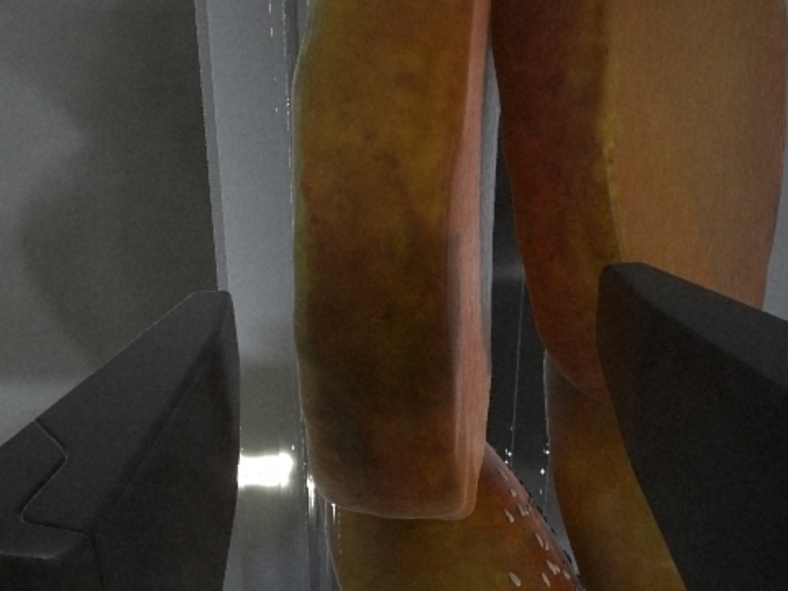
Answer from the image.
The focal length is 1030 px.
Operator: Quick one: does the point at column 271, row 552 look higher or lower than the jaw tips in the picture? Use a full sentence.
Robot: In the picture, the point at column 271, row 552 appears lower than the jaw tips.
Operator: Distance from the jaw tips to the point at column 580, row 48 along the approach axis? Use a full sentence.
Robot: Along the gripper's pointing direction, the point at column 580, row 48 lies ahead of the fingertips by 1.6 in.
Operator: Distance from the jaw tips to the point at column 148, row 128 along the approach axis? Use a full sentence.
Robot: Along the gripper's pointing direction, the point at column 148, row 128 lies ahead of the fingertips by 2.8 in.
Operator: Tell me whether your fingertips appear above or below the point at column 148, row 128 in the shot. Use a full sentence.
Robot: In the shot, the fingertips are below the point at column 148, row 128.
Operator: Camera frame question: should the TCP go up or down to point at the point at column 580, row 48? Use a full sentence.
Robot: To face the point at column 580, row 48 head-on, the arm should shift in its camera frame up.
